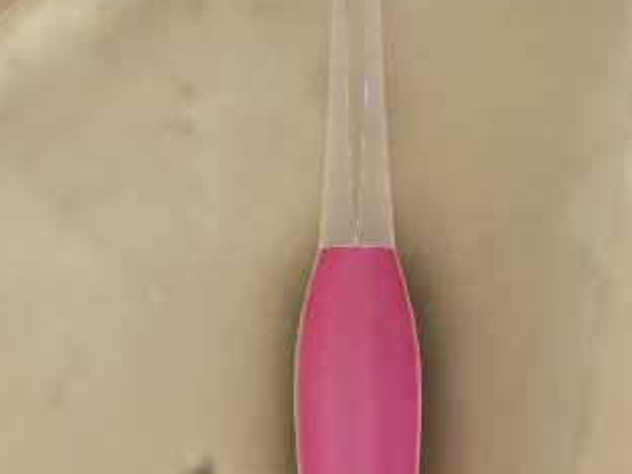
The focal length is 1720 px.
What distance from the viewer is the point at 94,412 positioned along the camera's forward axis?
18.0cm

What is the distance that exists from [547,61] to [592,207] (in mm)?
16

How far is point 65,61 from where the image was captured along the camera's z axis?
0.602 ft

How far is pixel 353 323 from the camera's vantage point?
6.74 inches

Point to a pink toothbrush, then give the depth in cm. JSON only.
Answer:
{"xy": [377, 345], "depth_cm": 17.1}

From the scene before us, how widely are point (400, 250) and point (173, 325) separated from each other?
0.082ft

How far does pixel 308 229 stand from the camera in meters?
0.18

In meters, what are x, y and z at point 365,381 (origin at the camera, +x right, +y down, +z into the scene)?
(0.005, 0.014, 0.170)

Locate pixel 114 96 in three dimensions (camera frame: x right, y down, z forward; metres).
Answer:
(-0.021, -0.015, 0.183)

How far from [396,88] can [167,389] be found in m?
0.04

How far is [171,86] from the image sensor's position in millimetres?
183

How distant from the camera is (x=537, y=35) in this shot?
0.18 m

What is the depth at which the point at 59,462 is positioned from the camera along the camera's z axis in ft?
0.59

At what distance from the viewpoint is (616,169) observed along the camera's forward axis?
0.18 m
